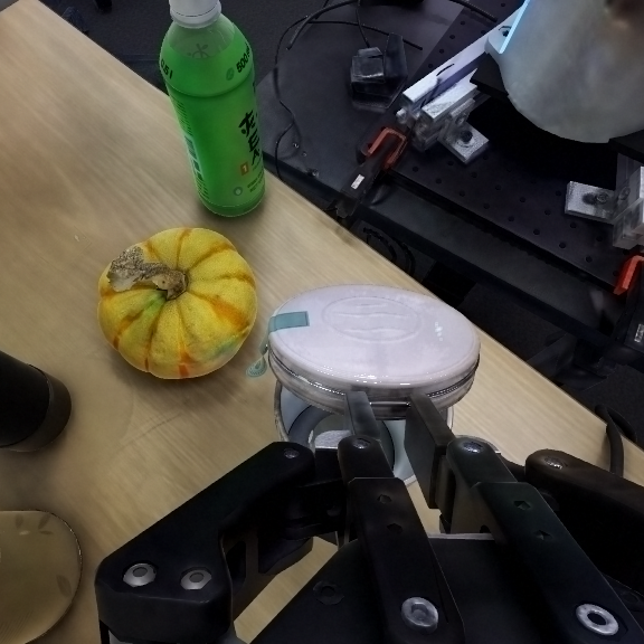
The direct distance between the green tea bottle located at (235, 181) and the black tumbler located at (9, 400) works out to 24.4 cm.
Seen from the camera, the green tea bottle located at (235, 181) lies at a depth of 40.9 cm.
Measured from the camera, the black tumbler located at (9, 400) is 31.0 cm away.
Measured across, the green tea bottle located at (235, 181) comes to 6.1 cm.
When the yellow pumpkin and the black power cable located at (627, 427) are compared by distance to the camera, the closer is the yellow pumpkin.
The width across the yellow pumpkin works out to 12.3 cm.
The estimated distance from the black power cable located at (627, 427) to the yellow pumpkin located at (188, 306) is 40.9 cm.
